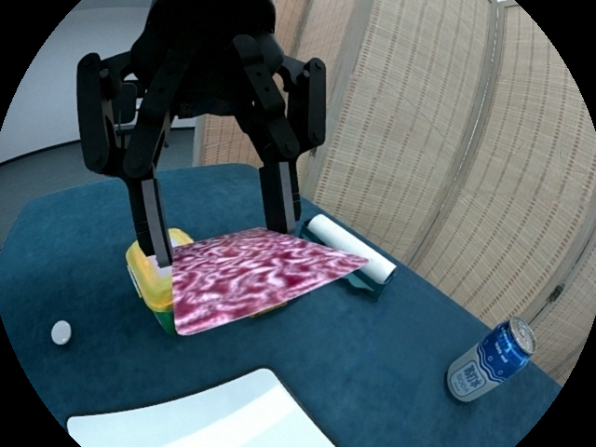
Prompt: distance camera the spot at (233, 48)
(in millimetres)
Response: 73 millimeters, roughly.

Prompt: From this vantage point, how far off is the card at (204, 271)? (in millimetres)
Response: About 67 millimeters from the camera.

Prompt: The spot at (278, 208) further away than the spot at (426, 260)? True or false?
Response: false

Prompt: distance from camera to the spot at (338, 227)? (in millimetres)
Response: Maybe 346 millimeters.

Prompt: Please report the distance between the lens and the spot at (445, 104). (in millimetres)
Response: Approximately 463 millimeters.

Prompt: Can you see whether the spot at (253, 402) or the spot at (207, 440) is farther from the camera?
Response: The spot at (253, 402) is the farther one.

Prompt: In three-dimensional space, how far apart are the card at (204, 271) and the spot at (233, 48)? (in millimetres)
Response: I'd say 97 millimeters.

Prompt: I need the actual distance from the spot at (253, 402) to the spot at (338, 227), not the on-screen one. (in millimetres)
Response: Approximately 276 millimeters.

